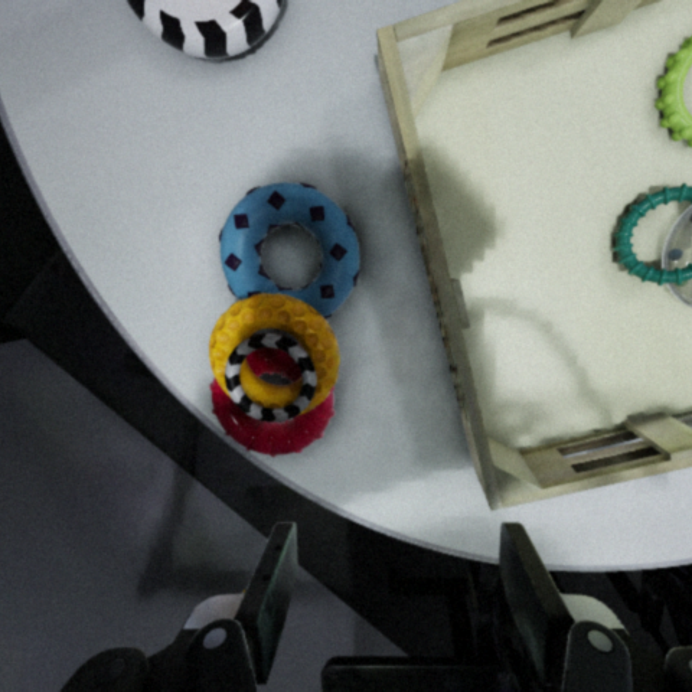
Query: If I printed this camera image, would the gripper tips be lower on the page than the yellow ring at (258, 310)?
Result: yes
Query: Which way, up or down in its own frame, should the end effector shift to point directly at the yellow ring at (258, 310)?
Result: up
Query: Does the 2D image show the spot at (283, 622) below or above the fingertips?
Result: below
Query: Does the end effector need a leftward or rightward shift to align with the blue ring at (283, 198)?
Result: left
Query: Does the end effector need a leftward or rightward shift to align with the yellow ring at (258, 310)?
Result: left
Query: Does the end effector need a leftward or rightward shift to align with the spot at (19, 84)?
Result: left
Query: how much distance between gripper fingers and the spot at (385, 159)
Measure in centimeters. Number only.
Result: 22.9
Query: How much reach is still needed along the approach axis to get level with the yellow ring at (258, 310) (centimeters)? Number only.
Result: 10.6
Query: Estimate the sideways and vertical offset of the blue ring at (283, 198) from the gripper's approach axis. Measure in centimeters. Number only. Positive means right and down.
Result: [-6.9, -14.2]
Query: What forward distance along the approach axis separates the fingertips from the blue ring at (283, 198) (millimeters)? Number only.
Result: 124
